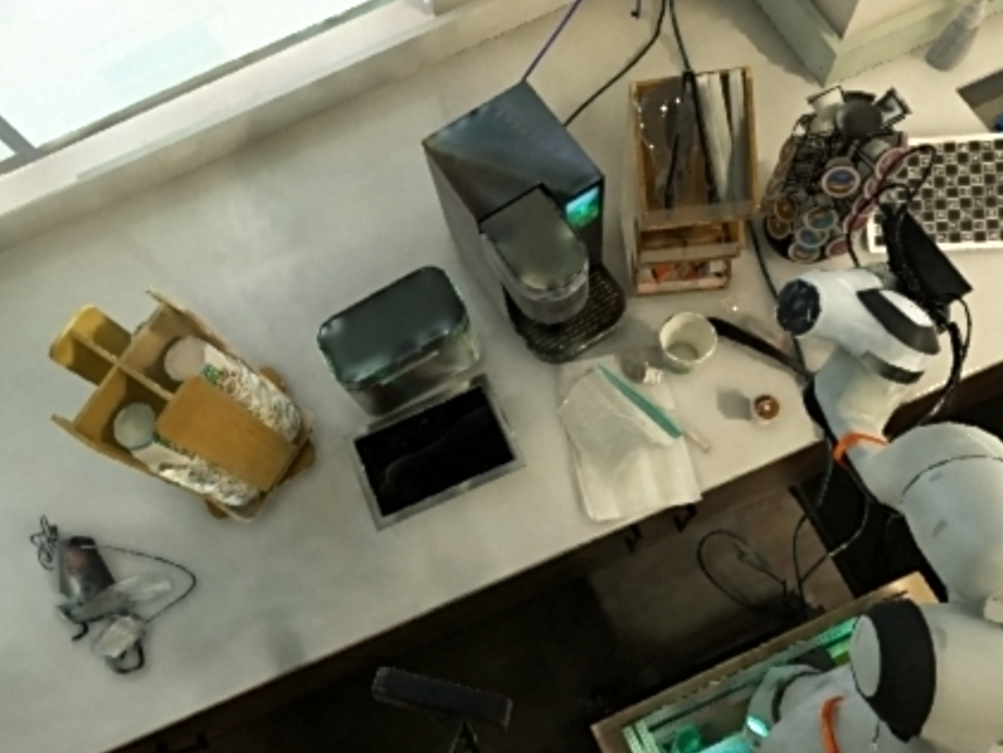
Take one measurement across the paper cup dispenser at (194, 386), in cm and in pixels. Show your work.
Actual size ≈ 22.1 cm
Edge pixels: (136, 469), (226, 342)
Apparent size = √((226 - 136)² + (469 - 342)²) = 156 px
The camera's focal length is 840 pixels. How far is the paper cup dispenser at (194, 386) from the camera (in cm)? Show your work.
Distance from the camera = focal length × actual size / apparent size = 840 × 22.1 / 156 = 119.0 cm
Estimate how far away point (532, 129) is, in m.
1.327
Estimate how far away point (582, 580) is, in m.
2.201
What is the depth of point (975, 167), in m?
1.469
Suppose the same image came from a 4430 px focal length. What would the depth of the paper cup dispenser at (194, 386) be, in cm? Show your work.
Distance from the camera = focal length × actual size / apparent size = 4430 × 22.1 / 156 = 627.6 cm
